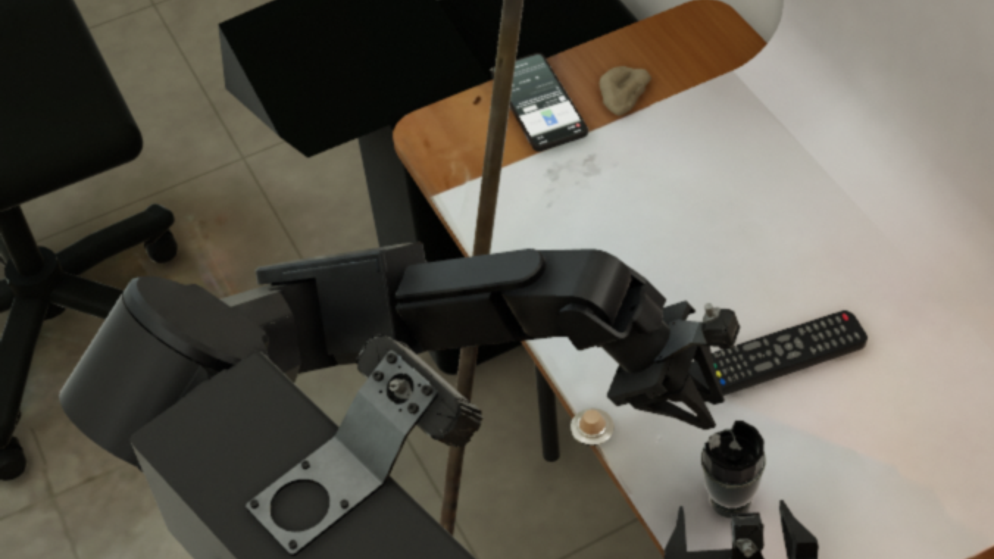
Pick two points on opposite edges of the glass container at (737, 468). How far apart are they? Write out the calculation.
Actual size ≈ 6.1 cm
Endpoints: (703, 471), (766, 466)
Size in pixels = √((766 - 703)² + (471 - 466)²) = 63 px
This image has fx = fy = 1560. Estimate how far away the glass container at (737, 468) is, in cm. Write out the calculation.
Distance from the camera = focal length × actual size / size in pixels = 1560 × 6.1 / 63 = 151.0 cm
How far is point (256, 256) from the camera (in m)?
2.779
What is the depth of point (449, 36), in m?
2.141
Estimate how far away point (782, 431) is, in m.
1.623
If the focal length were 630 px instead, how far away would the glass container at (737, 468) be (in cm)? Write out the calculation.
Distance from the camera = focal length × actual size / size in pixels = 630 × 6.1 / 63 = 61.0 cm
